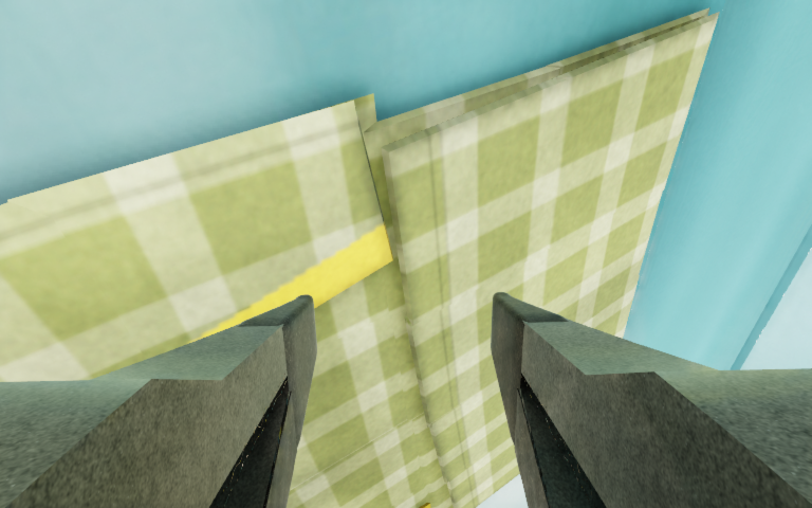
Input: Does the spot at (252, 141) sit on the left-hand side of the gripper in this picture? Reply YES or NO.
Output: YES
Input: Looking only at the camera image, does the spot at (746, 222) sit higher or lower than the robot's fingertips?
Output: higher
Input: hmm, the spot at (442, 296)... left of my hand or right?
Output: right
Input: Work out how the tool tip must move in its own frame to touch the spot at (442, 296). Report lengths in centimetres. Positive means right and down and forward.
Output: [1.5, 2.3, 7.5]
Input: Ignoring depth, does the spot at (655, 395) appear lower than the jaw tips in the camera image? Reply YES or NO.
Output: YES
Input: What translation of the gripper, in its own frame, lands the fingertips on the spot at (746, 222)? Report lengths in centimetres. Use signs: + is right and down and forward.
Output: [25.5, 3.7, 24.8]
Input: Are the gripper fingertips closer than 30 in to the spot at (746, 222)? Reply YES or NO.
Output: YES
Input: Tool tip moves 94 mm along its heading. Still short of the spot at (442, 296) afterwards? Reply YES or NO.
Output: NO
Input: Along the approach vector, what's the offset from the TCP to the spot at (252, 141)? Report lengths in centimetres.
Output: 1.9
